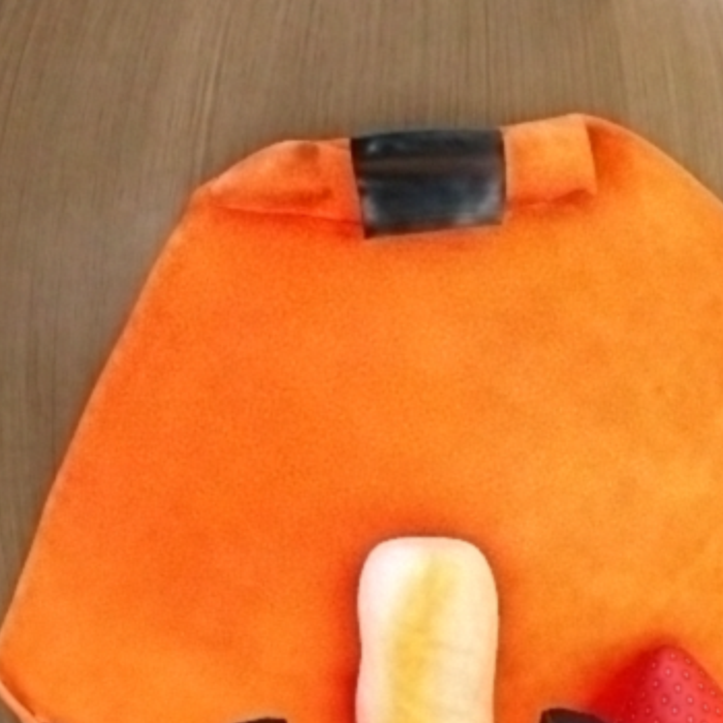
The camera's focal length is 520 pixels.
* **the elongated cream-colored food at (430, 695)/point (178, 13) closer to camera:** the elongated cream-colored food at (430, 695)
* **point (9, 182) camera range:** 12 centimetres
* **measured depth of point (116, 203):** 12 centimetres
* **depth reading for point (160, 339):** 11 centimetres
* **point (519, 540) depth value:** 11 centimetres
